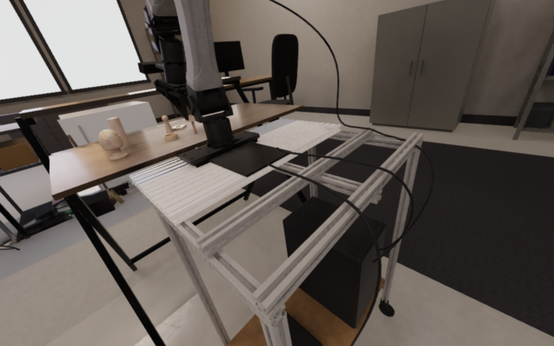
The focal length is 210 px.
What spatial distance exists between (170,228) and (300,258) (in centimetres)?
30.2

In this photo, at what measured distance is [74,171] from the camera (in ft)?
1.70

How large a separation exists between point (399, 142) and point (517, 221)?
1186mm

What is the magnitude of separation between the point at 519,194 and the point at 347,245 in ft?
4.96

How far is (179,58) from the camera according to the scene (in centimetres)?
57.8

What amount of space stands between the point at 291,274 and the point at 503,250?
1.31 metres

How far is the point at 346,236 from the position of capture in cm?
54.8

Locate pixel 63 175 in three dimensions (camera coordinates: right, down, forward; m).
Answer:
(-0.507, 0.006, 0.506)

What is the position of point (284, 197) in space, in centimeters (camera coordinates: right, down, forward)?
(1.3, 4.0, 34.2)

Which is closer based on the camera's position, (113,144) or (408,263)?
(113,144)

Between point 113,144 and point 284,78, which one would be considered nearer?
point 113,144

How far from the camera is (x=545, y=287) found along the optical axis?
79.7 centimetres

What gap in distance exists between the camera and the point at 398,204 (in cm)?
132.9

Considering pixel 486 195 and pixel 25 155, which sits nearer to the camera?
pixel 486 195

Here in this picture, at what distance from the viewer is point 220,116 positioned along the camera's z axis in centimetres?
48.8

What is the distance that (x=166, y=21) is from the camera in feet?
1.73

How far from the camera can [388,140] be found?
51.8cm
